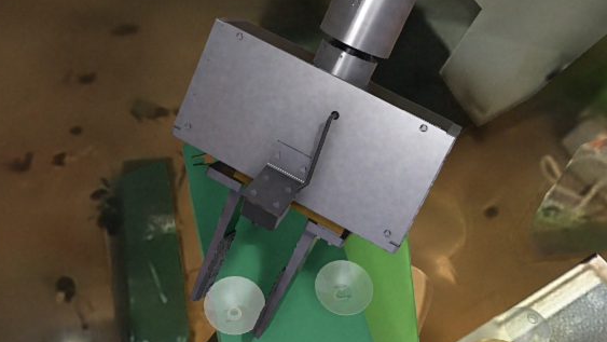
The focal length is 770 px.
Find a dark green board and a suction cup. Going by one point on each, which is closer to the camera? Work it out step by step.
Dark green board: at (140, 312), depth ≈ 150.2 cm
Suction cup: at (228, 298), depth ≈ 55.1 cm
Comparison: 55.1 < 150.2
Closer: suction cup
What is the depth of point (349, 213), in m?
0.476
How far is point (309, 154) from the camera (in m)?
0.478
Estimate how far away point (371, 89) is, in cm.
47.8
